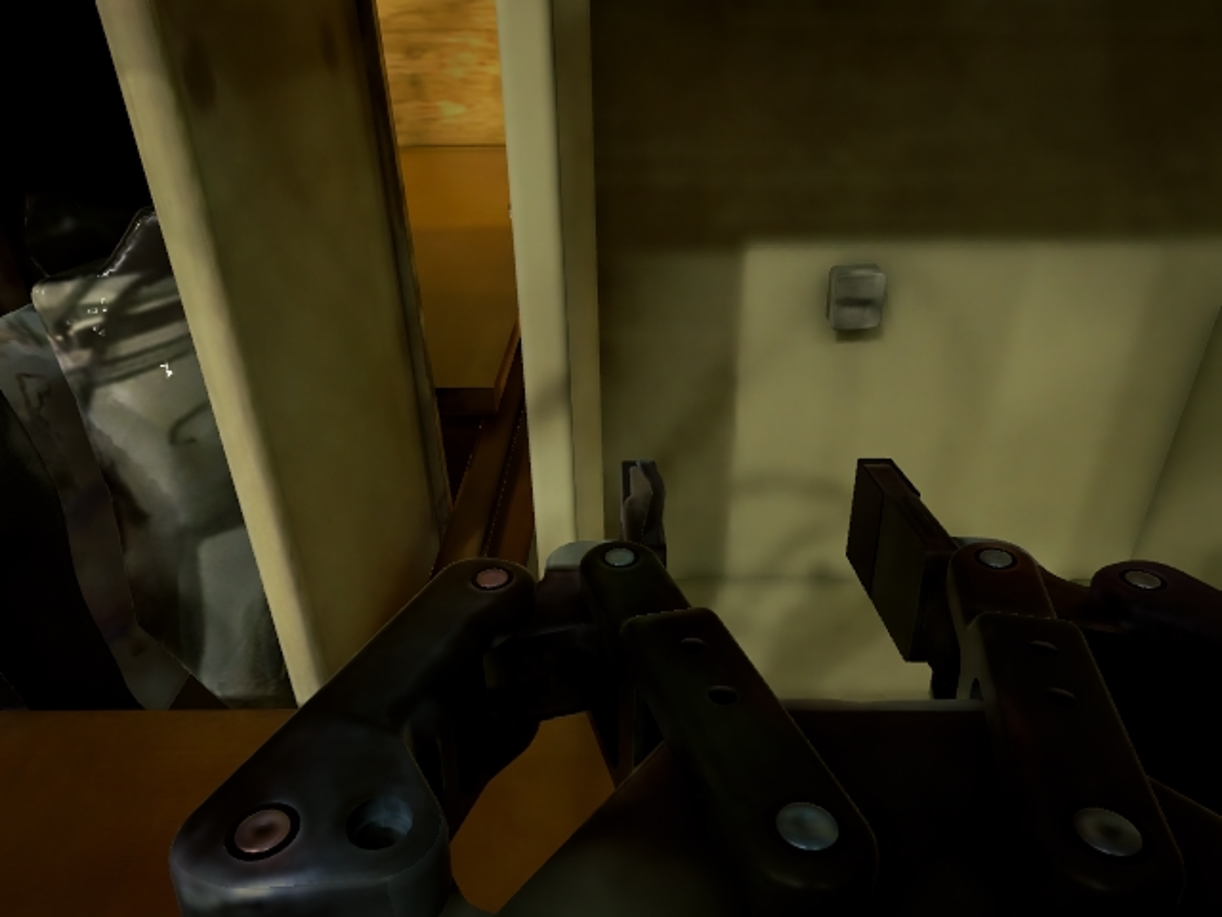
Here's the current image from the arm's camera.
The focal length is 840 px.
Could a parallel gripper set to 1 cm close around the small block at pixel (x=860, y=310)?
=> No
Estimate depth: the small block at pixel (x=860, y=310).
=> Roughly 37.3 cm
